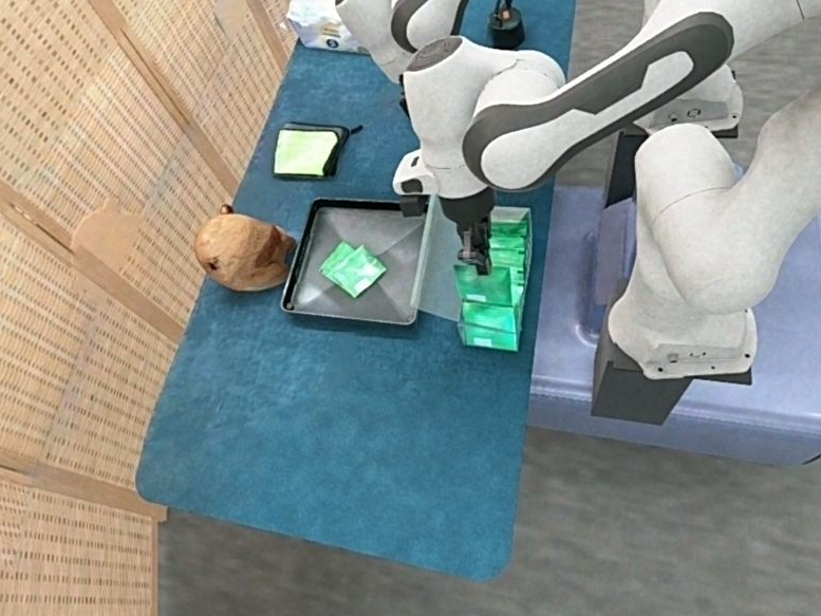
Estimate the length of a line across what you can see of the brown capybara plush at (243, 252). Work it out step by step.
True span ≈ 14.9 cm
Endpoints: (228, 287), (258, 220)
Span in the image = √((258 − 228)² + (287 − 220)²) = 73 px
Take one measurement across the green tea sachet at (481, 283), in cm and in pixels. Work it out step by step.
True span ≈ 8.4 cm
Endpoints: (456, 283), (511, 285)
Span in the image = √((511 − 456)² + (285 − 283)²) = 55 px
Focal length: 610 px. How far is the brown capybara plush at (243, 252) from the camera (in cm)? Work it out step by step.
Depth = focal length × true span ÷ span in the image = 610 × 14.9 ÷ 73 = 124.5 cm
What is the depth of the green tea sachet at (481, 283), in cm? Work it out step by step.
Depth = focal length × true span ÷ span in the image = 610 × 8.4 ÷ 55 = 93.2 cm
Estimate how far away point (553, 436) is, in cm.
169.1
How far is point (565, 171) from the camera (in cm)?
208.7
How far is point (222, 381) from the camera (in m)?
1.170
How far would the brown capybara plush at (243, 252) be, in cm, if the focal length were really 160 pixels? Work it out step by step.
Depth = focal length × true span ÷ span in the image = 160 × 14.9 ÷ 73 = 32.7 cm
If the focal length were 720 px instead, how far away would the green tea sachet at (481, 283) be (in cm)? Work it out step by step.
Depth = focal length × true span ÷ span in the image = 720 × 8.4 ÷ 55 = 110.0 cm
